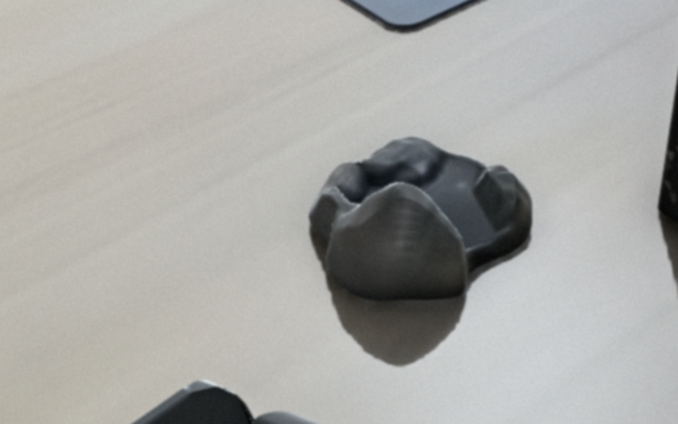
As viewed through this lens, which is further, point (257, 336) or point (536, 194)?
point (536, 194)

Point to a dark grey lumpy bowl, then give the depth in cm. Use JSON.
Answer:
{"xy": [429, 217], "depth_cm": 23.2}

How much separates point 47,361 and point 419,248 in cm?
10.9

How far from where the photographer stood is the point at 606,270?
251 millimetres

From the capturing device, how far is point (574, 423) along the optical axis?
21.5cm

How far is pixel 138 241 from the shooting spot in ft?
0.923

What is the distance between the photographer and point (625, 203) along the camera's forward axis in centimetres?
27.0

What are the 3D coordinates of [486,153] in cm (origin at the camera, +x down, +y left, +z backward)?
(-2.0, -5.0, -29.6)

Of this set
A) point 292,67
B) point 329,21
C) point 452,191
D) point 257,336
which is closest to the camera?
point 257,336

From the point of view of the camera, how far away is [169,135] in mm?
324

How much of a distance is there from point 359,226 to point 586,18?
17.2 centimetres

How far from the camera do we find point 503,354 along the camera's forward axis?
23.3cm

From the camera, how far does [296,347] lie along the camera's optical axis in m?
0.242

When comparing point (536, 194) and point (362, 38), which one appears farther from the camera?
point (362, 38)

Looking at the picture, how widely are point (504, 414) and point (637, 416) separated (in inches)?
1.23

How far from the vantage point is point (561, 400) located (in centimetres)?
22.1

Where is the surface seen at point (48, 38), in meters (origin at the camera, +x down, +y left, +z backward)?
(-0.080, 0.133, -0.392)

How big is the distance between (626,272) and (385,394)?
3.09 inches
